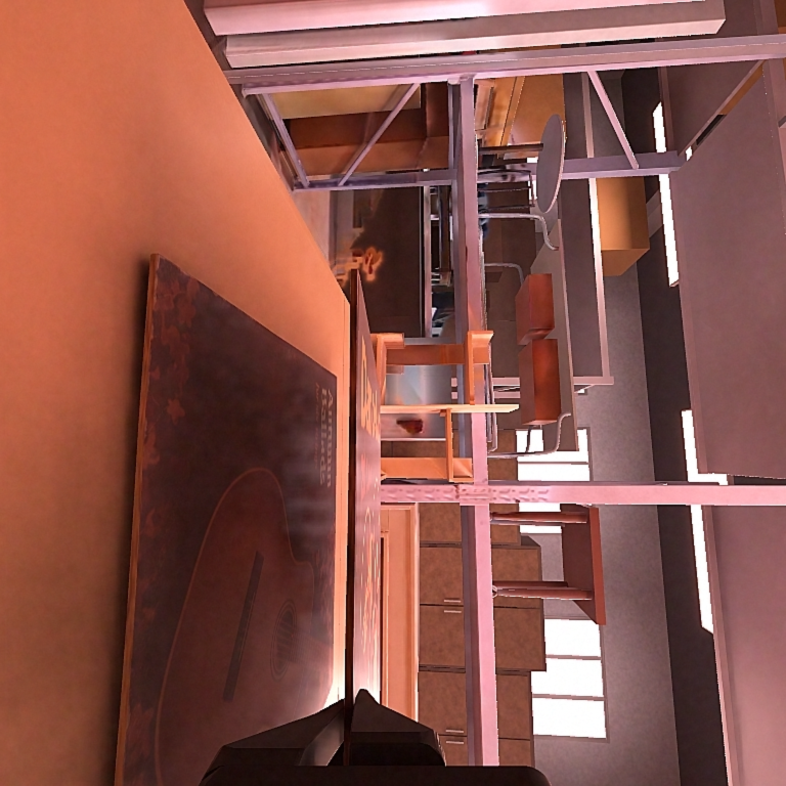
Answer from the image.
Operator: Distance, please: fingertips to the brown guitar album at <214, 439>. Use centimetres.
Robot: Around 12.5 centimeters
